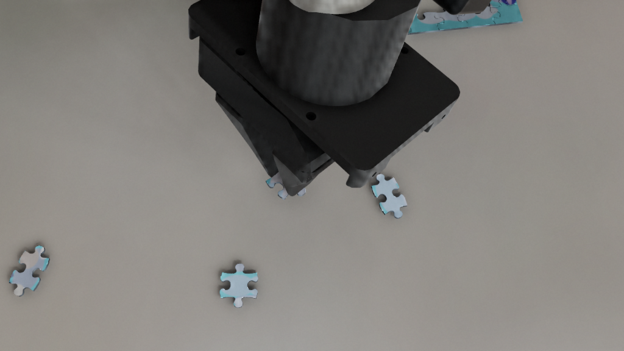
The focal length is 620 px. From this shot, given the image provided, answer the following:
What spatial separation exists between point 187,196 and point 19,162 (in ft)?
0.346

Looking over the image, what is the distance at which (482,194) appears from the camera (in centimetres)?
37.9

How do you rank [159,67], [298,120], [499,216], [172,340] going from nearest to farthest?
[298,120] → [172,340] → [499,216] → [159,67]

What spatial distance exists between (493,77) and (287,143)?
211 mm

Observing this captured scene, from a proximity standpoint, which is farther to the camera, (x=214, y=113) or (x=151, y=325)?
(x=214, y=113)

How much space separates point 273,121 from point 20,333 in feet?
0.650

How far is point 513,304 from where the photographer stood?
35.3cm

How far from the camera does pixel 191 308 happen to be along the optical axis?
0.347m

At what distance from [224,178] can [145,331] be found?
0.324 ft

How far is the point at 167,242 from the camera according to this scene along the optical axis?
36.1cm

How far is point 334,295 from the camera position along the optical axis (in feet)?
1.155

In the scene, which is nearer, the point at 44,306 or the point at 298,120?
the point at 298,120

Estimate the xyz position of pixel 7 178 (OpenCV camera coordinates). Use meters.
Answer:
(-0.182, 0.002, 0.373)

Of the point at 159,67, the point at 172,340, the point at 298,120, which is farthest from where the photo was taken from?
the point at 159,67

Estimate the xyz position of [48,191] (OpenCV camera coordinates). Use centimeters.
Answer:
(-15.7, 0.9, 37.0)

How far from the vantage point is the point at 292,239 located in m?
0.364

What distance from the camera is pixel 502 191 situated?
380mm

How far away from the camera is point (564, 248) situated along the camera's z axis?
36.7cm

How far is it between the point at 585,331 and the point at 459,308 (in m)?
0.072

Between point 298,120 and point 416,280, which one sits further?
point 416,280

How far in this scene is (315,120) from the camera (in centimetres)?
23.5

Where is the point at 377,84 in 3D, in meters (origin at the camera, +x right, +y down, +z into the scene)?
(0.025, -0.035, 0.240)

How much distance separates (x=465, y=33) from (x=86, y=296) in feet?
0.961
